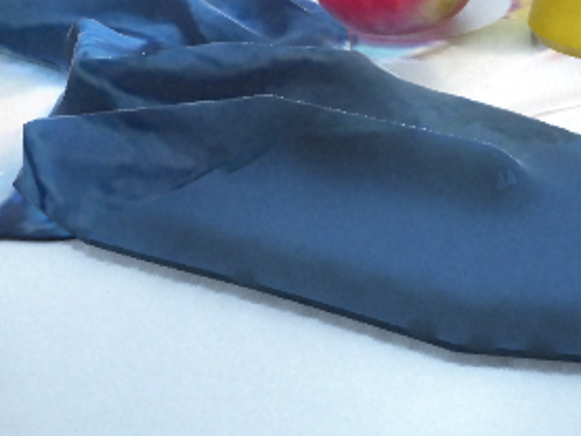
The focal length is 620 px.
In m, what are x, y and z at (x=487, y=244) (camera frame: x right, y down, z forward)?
(0.042, 0.006, 0.126)

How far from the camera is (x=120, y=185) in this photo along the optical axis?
0.474 ft

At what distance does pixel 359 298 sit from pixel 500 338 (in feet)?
0.091

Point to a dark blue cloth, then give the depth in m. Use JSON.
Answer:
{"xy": [204, 107], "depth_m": 0.155}

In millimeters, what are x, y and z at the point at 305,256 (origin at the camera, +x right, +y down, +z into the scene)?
(3, 8, 125)

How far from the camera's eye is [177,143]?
151 millimetres

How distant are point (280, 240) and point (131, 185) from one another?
39 mm

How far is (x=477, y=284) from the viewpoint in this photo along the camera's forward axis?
116 millimetres

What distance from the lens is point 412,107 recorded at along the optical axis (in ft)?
0.585

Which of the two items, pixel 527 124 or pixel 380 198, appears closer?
pixel 380 198

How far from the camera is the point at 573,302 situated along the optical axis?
111mm

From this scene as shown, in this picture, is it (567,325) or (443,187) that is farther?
(443,187)

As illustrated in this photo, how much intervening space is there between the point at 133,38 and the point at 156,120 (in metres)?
0.075

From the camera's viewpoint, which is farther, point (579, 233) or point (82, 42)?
point (82, 42)

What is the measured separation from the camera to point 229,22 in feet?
0.685

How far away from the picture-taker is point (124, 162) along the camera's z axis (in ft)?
0.486

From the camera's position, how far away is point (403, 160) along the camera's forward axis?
5.65 inches

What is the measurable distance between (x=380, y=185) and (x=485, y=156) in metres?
0.024
